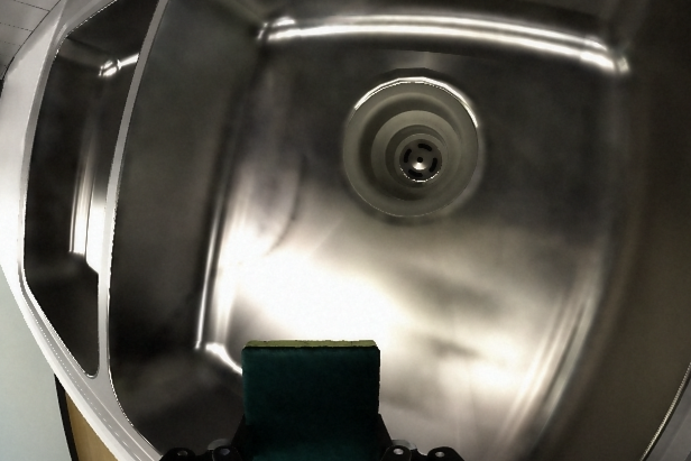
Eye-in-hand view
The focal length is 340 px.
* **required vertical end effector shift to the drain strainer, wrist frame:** 183 mm up
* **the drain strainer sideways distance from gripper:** 100 mm right
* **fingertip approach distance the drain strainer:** 115 mm
